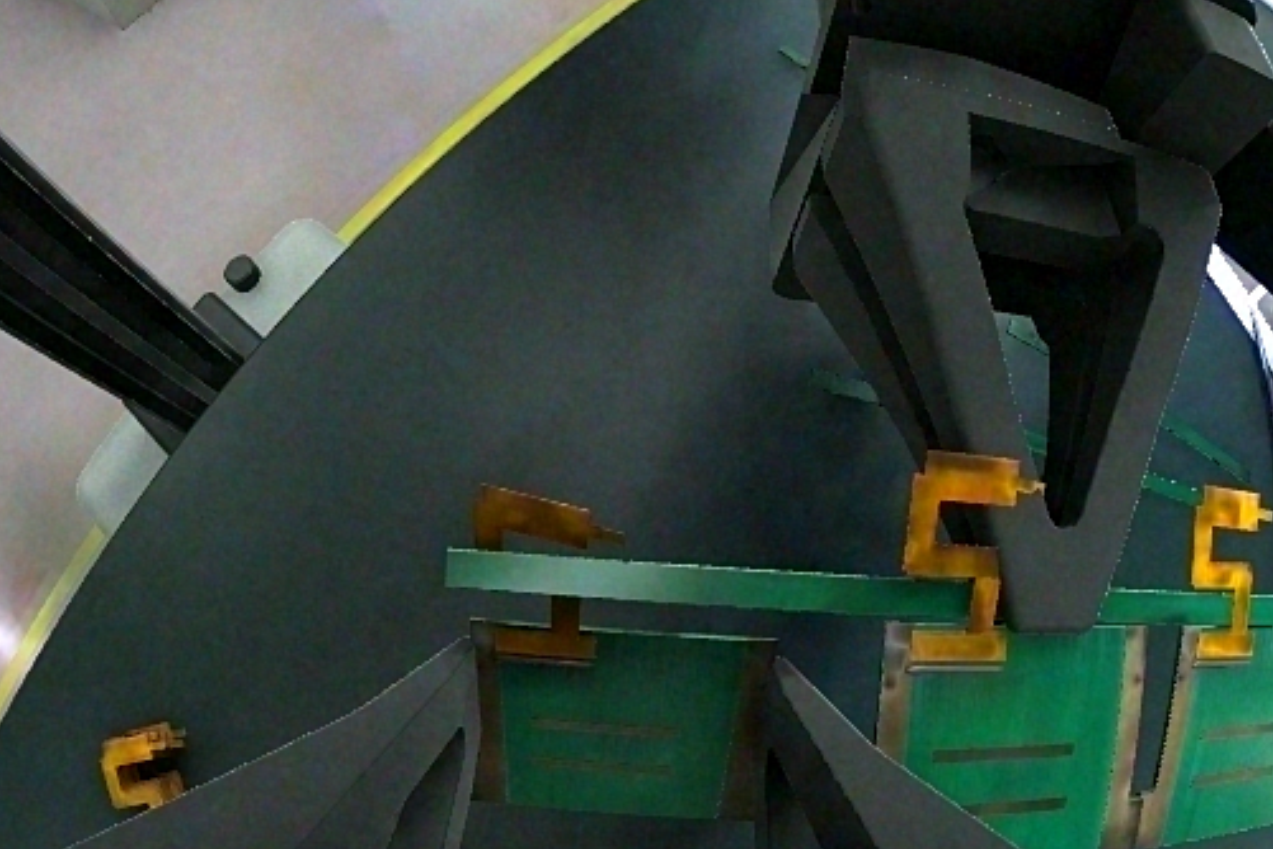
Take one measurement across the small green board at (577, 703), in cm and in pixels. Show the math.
True span ≈ 4.5 cm
Edges: (478, 695), (759, 719)
Span in the image = √((759 − 478)² + (719 − 695)²) = 282 px
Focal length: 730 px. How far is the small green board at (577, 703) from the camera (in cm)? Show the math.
Depth = focal length × true span ÷ span in the image = 730 × 4.5 ÷ 282 = 11.6 cm
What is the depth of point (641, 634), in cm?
10.6
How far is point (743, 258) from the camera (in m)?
0.189
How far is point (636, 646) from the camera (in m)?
0.107
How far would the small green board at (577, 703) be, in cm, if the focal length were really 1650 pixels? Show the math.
Depth = focal length × true span ÷ span in the image = 1650 × 4.5 ÷ 282 = 26.3 cm
